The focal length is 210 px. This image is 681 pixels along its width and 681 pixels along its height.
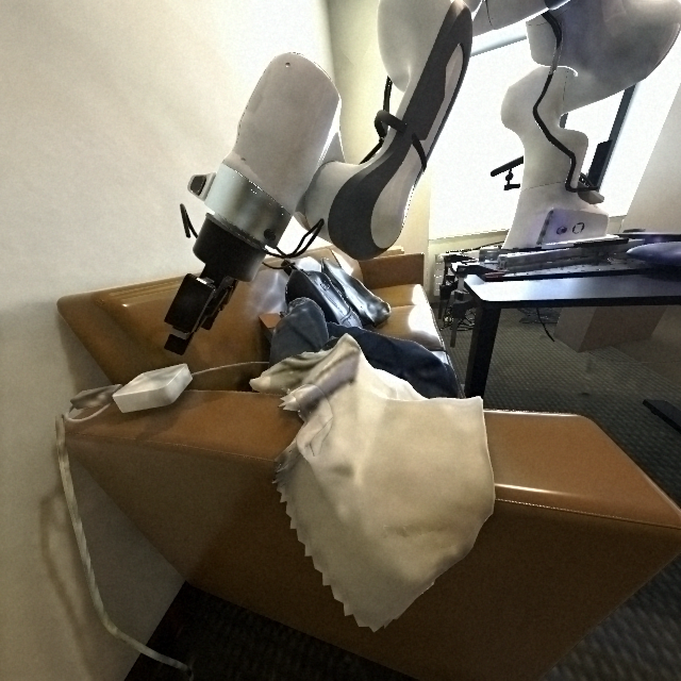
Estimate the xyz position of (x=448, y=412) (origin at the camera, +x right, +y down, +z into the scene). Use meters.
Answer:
(0.114, 0.076, 0.224)

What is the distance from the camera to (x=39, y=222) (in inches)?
13.64

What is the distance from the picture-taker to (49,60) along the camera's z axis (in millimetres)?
357

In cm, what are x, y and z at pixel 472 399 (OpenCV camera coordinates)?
(14.7, 6.6, 23.7)

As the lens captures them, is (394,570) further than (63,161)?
No

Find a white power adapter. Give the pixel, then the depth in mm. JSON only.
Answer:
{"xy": [137, 393], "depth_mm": 298}

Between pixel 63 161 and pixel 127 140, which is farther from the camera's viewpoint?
pixel 127 140

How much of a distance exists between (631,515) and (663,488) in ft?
3.608

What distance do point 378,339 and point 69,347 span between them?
0.594m

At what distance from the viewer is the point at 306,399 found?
0.845 ft

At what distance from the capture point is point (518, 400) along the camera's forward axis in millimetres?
1107

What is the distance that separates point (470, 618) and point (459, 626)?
0.033 meters

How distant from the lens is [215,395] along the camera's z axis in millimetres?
322

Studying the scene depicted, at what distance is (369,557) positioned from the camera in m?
0.152

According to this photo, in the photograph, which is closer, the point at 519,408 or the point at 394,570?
the point at 394,570

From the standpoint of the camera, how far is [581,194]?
0.504 m

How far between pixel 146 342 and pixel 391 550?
1.420 ft

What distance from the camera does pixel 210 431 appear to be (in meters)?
0.256

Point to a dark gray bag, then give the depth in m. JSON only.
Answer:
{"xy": [352, 285], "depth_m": 1.226}

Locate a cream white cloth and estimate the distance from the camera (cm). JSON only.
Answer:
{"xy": [359, 462], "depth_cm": 18.7}
